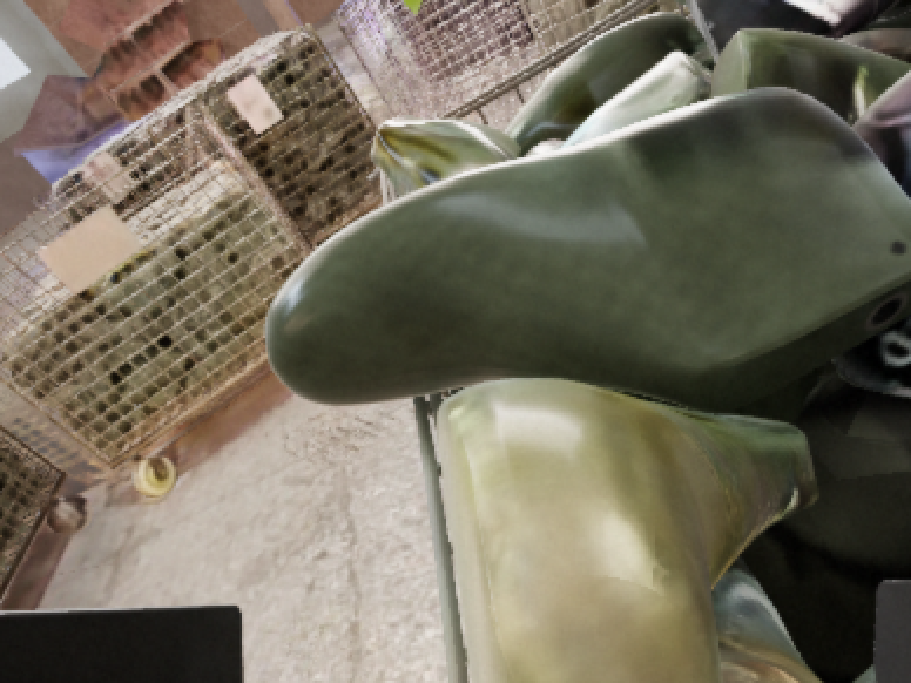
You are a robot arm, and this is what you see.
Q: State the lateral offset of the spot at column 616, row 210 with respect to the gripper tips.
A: right by 3.2 centimeters
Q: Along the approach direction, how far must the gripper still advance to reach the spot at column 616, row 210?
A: 17.8 centimeters
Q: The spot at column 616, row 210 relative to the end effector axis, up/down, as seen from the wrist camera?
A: up by 9.0 centimeters
